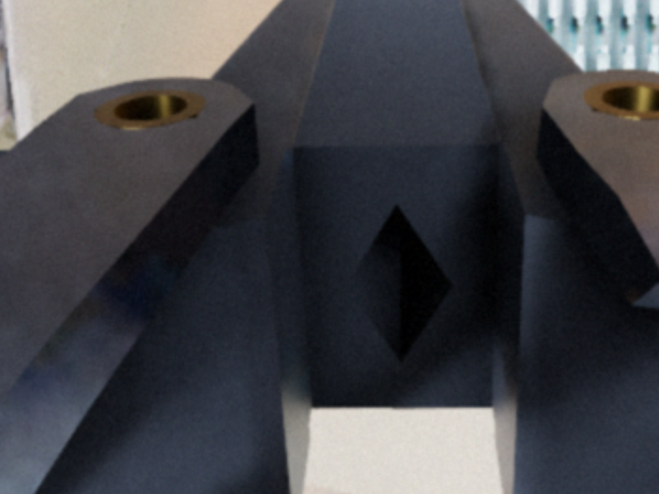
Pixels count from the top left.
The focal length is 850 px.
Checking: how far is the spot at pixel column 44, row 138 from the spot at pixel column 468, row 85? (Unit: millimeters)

About 33 mm, straight-line.

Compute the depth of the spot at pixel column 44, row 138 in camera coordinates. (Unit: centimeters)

Its depth is about 4.4 cm.

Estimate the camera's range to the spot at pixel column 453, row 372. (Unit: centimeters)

The depth is 6.4 cm.

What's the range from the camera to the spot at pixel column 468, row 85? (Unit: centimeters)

6.5 cm from the camera.

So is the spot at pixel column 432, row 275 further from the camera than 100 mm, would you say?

No

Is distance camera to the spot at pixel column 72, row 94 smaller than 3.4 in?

No

